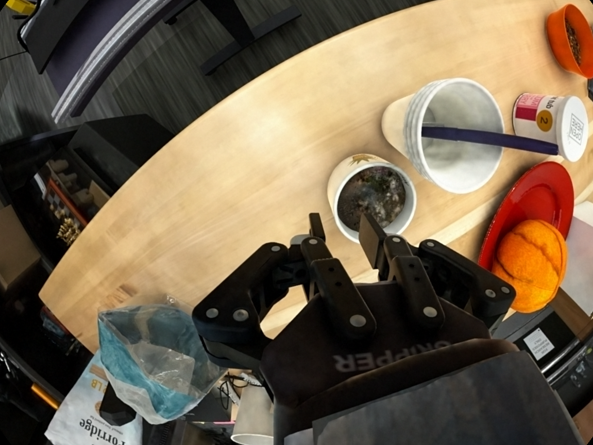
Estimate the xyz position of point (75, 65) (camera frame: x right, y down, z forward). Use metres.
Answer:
(-0.386, -0.271, 0.254)

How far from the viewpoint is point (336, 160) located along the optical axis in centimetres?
25.4

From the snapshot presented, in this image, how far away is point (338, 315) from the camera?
0.239 ft

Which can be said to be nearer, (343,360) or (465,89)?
(343,360)

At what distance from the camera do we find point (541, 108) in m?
0.170

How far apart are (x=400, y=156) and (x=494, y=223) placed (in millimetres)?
165

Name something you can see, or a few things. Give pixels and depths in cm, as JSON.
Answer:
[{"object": "purple-blue pen", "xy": [491, 141], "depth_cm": 13.4}, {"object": "orange pumpkin", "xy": [536, 264], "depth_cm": 21.3}]

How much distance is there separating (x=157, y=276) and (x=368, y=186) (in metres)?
0.302

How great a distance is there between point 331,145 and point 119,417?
0.541 meters

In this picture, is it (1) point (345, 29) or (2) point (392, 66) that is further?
(1) point (345, 29)

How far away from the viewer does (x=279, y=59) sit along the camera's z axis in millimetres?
1037

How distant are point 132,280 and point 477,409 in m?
0.414

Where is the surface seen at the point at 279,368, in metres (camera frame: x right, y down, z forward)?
(-0.005, 0.041, 0.062)

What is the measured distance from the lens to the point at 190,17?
913mm

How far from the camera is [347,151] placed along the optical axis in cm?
25.0

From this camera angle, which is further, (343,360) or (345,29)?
(345,29)

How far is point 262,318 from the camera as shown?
107 millimetres

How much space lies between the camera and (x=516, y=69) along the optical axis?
0.195 m
